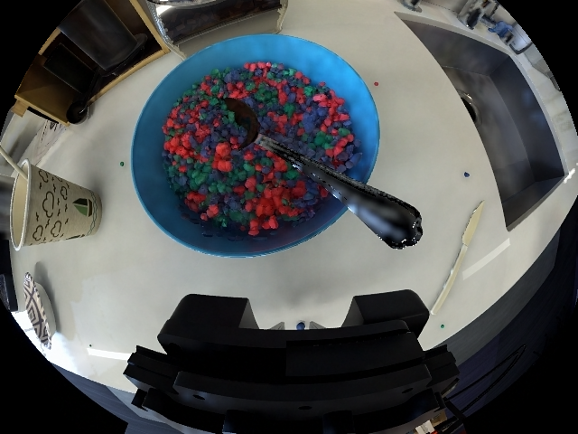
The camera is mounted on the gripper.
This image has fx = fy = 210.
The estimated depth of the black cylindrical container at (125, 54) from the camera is 16 cm.
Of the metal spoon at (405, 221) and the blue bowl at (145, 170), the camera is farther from the blue bowl.
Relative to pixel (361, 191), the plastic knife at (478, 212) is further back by 7 cm.
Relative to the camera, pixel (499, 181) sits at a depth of 32 cm.
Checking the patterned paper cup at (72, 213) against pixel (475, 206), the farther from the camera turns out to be pixel (475, 206).
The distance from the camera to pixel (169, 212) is 13 cm.
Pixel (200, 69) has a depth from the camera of 14 cm.
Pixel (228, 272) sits 17 cm from the camera.
